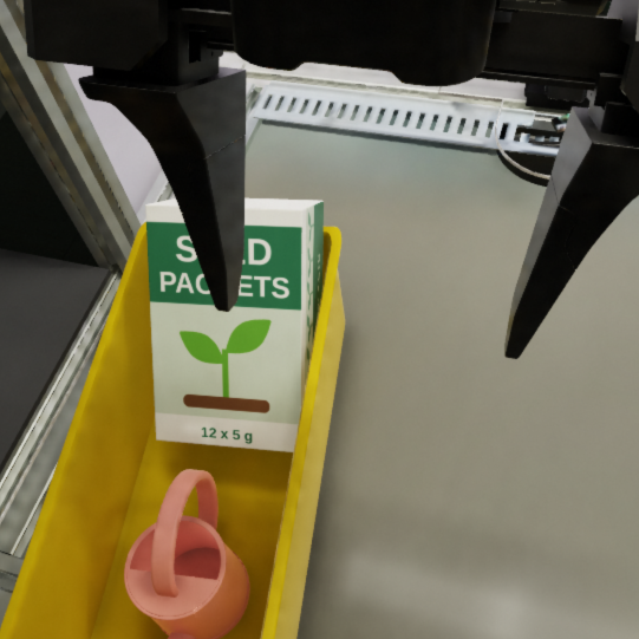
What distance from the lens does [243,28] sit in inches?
5.53

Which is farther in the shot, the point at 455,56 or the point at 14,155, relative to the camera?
the point at 14,155

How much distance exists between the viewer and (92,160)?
19.77 inches

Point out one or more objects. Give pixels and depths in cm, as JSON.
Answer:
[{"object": "watering can", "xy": [174, 580], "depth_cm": 36.6}]

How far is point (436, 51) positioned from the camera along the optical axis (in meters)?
0.134

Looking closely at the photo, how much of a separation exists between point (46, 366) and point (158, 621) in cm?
21.6

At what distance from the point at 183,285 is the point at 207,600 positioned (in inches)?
6.31

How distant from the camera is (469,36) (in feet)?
0.437

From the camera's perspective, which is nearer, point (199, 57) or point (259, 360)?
point (199, 57)

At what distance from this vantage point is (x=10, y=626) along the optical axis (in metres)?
0.343

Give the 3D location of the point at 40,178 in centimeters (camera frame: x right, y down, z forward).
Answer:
(-63.5, -32.0, 177.3)

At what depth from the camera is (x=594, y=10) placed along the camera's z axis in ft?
0.440

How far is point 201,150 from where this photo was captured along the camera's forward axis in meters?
0.214

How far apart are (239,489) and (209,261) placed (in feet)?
0.824

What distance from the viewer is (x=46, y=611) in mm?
370

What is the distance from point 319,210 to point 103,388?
0.503 ft

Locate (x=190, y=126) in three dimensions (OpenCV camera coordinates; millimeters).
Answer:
(-34, -51, 206)

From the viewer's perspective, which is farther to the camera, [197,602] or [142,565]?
[142,565]
